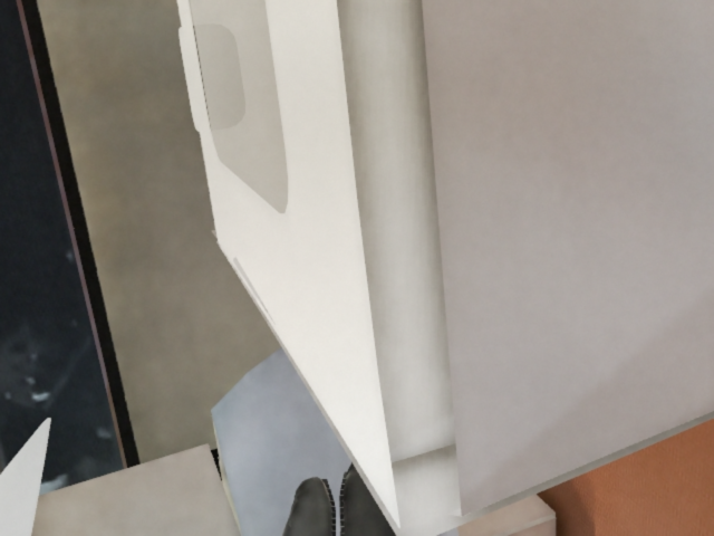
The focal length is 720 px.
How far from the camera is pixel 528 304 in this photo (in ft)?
0.21

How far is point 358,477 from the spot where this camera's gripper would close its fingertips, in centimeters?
0.9

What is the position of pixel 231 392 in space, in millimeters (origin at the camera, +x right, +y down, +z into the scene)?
(-50, 50, 288)

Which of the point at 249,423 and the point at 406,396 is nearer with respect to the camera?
the point at 406,396

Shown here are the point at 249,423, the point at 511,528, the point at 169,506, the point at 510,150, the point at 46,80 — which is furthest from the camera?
the point at 46,80

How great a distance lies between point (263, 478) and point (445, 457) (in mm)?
162

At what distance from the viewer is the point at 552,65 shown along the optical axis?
6.0 centimetres

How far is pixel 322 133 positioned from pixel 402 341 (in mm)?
24

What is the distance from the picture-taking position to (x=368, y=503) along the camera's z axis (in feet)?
0.29

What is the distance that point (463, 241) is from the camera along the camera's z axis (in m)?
0.06

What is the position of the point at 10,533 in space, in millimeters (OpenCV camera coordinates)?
(-94, 72, 196)

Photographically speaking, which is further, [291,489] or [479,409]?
[291,489]

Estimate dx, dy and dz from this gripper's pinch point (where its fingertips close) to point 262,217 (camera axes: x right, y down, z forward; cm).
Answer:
(-1.1, -4.0, 0.3)

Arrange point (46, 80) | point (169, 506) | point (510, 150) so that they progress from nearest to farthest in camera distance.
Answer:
point (510, 150)
point (169, 506)
point (46, 80)

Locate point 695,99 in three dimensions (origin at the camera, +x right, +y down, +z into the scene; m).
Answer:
(0.032, -0.016, 0.068)

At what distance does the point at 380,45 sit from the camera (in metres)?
0.06

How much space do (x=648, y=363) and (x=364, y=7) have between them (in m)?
0.04

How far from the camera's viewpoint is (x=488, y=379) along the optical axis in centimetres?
6.5

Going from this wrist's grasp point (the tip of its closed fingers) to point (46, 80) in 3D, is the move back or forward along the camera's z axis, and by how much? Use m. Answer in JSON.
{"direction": "forward", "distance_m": 0.662}

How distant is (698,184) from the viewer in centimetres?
7.1

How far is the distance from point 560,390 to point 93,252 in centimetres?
85.1

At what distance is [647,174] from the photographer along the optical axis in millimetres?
68

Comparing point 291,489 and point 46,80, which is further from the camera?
point 46,80

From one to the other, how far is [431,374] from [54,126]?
79.4 cm

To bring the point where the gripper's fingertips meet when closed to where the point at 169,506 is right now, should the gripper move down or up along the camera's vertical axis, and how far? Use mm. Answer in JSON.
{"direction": "down", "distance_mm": 46}

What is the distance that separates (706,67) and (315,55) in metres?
0.04

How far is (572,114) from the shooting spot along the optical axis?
62mm
